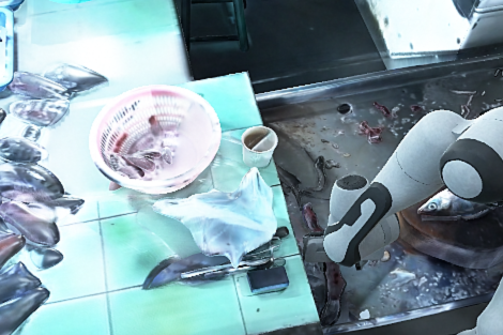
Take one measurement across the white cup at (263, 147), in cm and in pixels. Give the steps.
True size ≈ 7.9 cm
Edge pixels: (243, 147), (275, 147)
Size in pixels = 275 − 243 = 32 px
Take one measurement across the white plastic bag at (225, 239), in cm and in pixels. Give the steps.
True size ≈ 19.5 cm
Edge pixels: (210, 191), (235, 267)
Size in pixels = √((235 − 210)² + (267 − 191)²) = 80 px
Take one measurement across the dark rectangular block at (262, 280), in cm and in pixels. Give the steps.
True size ≈ 8.9 cm
Edge pixels: (248, 283), (286, 275)
Size in pixels = √((286 − 248)² + (283 − 275)²) = 39 px
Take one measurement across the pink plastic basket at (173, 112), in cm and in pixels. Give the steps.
True size ≈ 32.6 cm
Edge pixels: (95, 119), (214, 156)
Size in pixels = √((214 − 95)² + (156 − 119)²) = 125 px
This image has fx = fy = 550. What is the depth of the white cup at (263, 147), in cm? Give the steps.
Distance = focal length × true size ÷ size in pixels = 550 × 7.9 ÷ 32 = 135.8 cm
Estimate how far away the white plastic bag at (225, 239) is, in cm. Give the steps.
Distance = focal length × true size ÷ size in pixels = 550 × 19.5 ÷ 80 = 134.1 cm
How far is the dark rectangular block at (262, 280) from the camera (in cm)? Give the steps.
Distance = focal length × true size ÷ size in pixels = 550 × 8.9 ÷ 39 = 125.5 cm
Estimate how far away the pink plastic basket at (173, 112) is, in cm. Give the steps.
Distance = focal length × true size ÷ size in pixels = 550 × 32.6 ÷ 125 = 143.4 cm
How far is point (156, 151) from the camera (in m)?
1.452
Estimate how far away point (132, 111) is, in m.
1.474
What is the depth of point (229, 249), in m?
1.254
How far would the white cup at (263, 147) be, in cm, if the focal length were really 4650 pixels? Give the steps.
Distance = focal length × true size ÷ size in pixels = 4650 × 7.9 ÷ 32 = 1148.0 cm
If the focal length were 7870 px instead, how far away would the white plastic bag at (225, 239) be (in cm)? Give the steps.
Distance = focal length × true size ÷ size in pixels = 7870 × 19.5 ÷ 80 = 1918.3 cm
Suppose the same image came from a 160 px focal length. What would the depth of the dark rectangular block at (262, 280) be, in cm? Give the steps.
Distance = focal length × true size ÷ size in pixels = 160 × 8.9 ÷ 39 = 36.5 cm
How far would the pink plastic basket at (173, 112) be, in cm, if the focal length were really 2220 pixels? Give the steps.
Distance = focal length × true size ÷ size in pixels = 2220 × 32.6 ÷ 125 = 579.0 cm
